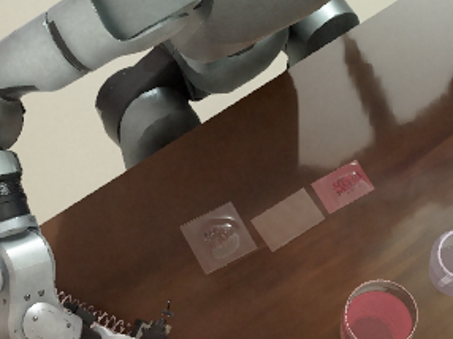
Prompt: width check, the beige plastic bag near column 306, row 214 vs 0.061 m: is it wider
Write 1 for yes and 0 for no.
Response: 0

Prompt: width check, the pink plastic bag near column 349, row 181 vs 0.08 m: is it wider
Write 1 for yes and 0 for no.
Response: 0

Prompt: Q: distance between the pink plastic bag near column 349, row 181 and the beige plastic bag near column 306, row 214 in m?
Response: 0.06 m

Prompt: Can u tell how long the beige plastic bag near column 306, row 214 is
Give it in m.
Response: 0.07 m

Prompt: length the pink plastic bag near column 349, row 181 please
Give it in m.
Response: 0.06 m

